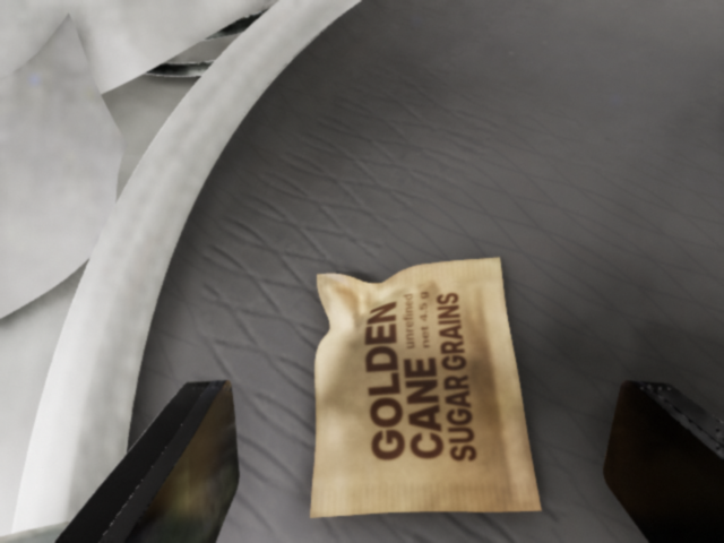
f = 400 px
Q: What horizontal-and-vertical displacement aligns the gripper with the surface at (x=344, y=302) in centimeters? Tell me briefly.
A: Approximately 1.6 cm to the left and 1.0 cm up.
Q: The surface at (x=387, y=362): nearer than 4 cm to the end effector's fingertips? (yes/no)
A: yes
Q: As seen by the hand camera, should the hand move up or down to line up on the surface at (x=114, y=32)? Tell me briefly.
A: Up from the camera's view.
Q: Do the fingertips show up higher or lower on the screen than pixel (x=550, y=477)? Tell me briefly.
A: The fingertips are higher in the shot.
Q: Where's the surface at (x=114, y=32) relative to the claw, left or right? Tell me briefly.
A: Left.
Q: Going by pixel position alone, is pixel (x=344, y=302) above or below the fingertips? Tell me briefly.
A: In the picture, pixel (x=344, y=302) is above the fingertips.
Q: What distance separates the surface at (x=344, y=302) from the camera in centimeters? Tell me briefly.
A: Roughly 10.4 cm from the viewpoint.
